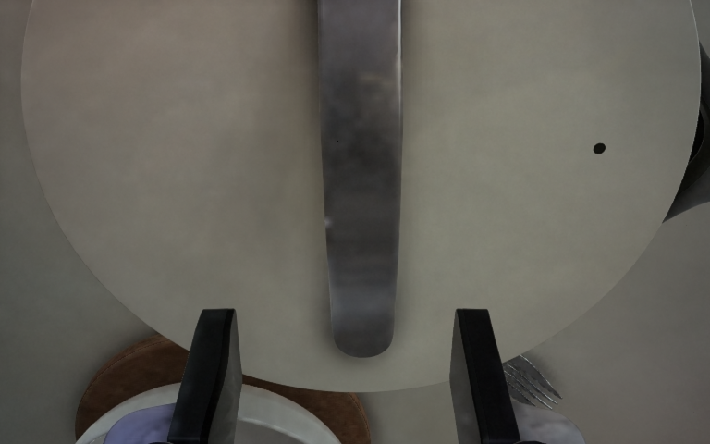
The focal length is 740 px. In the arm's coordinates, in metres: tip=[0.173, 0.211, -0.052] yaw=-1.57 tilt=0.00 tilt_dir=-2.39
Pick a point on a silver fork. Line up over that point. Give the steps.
Silver fork: at (524, 363)
Going straight down, the gripper lands at: (348, 216)
Offset right in the picture ≈ 0.103 m
Offset up in the picture ≈ -0.196 m
Picture right, in the arm's axes = (cos(yaw), sin(yaw)) = (cos(-1.57), sin(-1.57)) = (0.001, -1.000)
Picture up, in the arm's axes = (-sin(yaw), cos(yaw)) = (1.000, 0.001)
Move = offset right * picture right + offset up * picture up = 0.103 * (0.001, -1.000) + (-0.196) * (1.000, 0.001) = (-0.196, -0.103) m
Target = tip + move = (0.173, 0.211) + (-0.196, -0.103) = (-0.023, 0.108) m
Distance to move = sqrt((-0.196)^2 + (-0.103)^2) = 0.221 m
Already lined up (within 0.02 m)? 0.221 >= 0.02, so no
